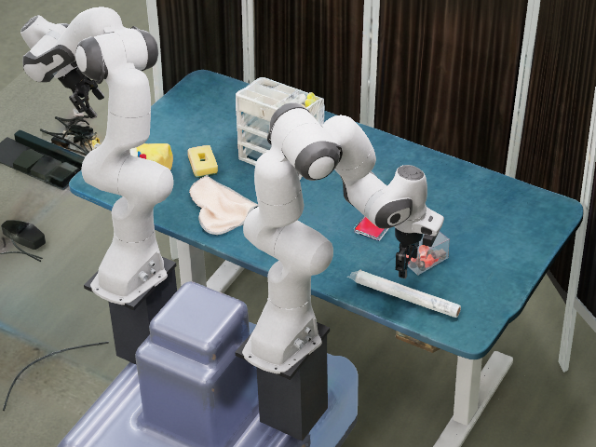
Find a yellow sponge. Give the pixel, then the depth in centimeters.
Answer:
[201, 155], 459.1 centimeters

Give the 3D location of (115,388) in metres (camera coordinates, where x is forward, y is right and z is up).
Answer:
(4.381, -0.527, -0.476)

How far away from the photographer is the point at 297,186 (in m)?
3.66

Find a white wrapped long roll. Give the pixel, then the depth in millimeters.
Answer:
(428,302), 4102 millimeters

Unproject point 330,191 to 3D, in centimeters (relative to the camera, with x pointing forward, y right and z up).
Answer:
(449.3, 9.5, 9.5)

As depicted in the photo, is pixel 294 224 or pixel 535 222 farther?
pixel 535 222

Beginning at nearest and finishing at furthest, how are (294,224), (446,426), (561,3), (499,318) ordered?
1. (294,224)
2. (499,318)
3. (561,3)
4. (446,426)

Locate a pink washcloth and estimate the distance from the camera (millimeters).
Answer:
[226,208], 4427 millimeters

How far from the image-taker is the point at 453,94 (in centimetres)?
488.4

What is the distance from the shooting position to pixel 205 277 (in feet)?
16.65

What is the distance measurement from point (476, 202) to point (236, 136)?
78.3 centimetres

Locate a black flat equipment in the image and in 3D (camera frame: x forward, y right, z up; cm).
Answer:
[61,168], at (568.3, -88.2, 20.7)

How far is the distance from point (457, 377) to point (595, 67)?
41.13 inches

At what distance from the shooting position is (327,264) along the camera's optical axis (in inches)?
148.86

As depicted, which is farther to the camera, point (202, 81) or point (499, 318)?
point (202, 81)

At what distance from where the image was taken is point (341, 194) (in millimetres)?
4482

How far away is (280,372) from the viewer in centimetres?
395.1

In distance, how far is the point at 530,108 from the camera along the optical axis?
4766 millimetres

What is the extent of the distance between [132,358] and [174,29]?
108.1 cm

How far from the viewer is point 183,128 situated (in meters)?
4.73

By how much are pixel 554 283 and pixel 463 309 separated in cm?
81.3
